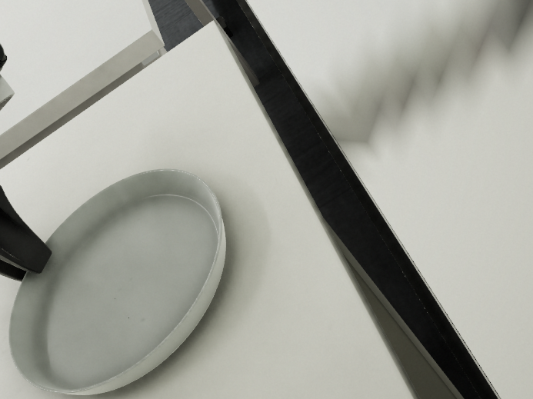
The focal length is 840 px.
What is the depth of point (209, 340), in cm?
52.7
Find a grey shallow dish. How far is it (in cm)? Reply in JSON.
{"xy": [138, 276], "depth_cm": 60.1}
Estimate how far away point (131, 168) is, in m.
0.709
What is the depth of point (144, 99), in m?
0.773
